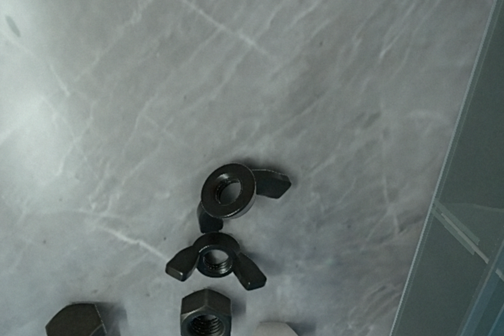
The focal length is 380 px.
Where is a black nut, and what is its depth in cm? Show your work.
Pixel: (191, 326)
Opposite edges: (179, 317), (232, 317)
Size in the image = 232 - 179 = 53 px
Real size ≈ 2.3 cm
Distance = focal length · real size / size in the image = 380 · 2.3 / 53 = 16.5 cm
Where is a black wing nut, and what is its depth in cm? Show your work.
Pixel: (204, 242)
Opposite edges: (176, 253), (257, 264)
Size in the image = √((257 - 176)² + (264 - 253)²) = 82 px
Real size ≈ 3.4 cm
Distance = focal length · real size / size in the image = 380 · 3.4 / 82 = 15.8 cm
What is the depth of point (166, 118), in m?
0.138
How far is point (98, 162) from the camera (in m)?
0.147
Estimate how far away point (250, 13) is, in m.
0.120
